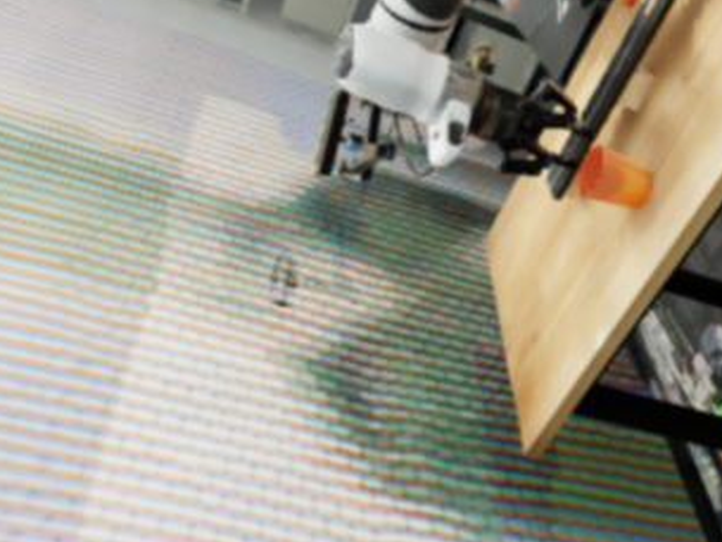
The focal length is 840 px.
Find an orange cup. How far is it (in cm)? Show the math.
Location: (606, 174)
Opposite edges: (581, 166), (648, 199)
Size in pixels = sqrt((648 - 581)**2 + (199 - 166)**2) = 75 px
Physical size ~ 10.9 cm
Distance = focal length * physical size / size in pixels = 840 * 10.9 / 75 = 122.1 cm
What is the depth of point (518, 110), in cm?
110.8
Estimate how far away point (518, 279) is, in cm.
157.3
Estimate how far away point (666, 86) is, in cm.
122.5
